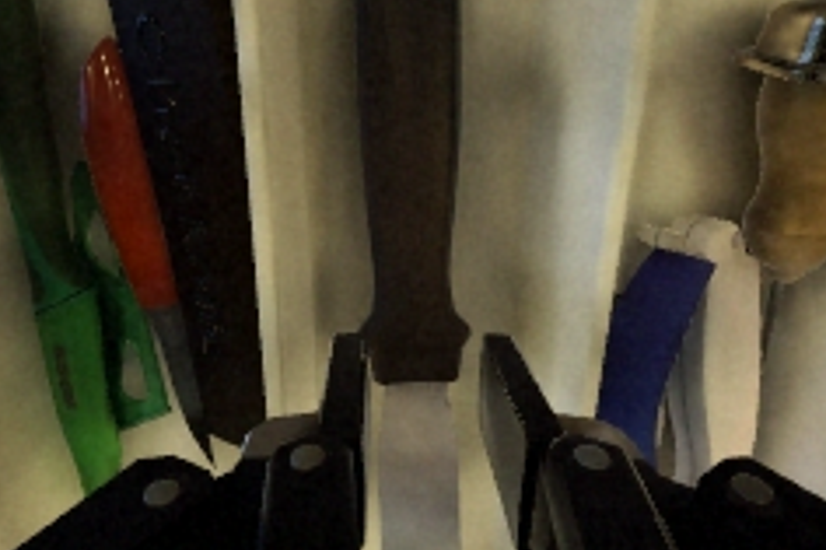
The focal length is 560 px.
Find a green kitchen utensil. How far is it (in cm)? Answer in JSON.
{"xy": [117, 313], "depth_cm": 19.4}
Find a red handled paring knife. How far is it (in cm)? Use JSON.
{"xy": [113, 159], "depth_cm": 17.2}
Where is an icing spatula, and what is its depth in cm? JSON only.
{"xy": [425, 355], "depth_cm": 16.9}
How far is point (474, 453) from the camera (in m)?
0.22
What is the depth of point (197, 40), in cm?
14.8
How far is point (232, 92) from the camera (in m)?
0.15
